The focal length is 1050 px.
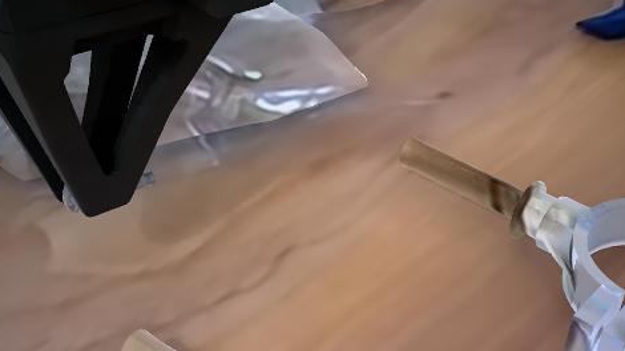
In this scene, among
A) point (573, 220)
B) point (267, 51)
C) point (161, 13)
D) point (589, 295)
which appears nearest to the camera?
point (161, 13)

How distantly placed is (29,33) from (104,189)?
0.233ft

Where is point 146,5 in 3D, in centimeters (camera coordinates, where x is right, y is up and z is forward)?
(-4.0, 4.1, 25.5)

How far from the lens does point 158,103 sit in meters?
0.288

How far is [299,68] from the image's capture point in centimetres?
44.7

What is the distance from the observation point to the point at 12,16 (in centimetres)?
23.4

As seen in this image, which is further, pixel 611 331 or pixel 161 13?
pixel 611 331

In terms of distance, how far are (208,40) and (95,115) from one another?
0.148 ft

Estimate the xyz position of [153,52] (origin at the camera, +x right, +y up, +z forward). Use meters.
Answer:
(-0.044, 0.034, 0.287)

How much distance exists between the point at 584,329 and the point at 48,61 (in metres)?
0.174

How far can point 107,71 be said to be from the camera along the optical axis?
297mm

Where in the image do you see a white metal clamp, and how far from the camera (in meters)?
(575, 230), 0.348 meters

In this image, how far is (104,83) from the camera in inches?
11.74

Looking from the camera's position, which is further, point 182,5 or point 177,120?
point 177,120

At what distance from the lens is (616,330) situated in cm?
30.9

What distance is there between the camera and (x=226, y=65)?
0.423 metres

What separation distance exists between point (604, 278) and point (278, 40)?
0.602 feet

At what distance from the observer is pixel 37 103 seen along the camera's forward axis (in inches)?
10.09
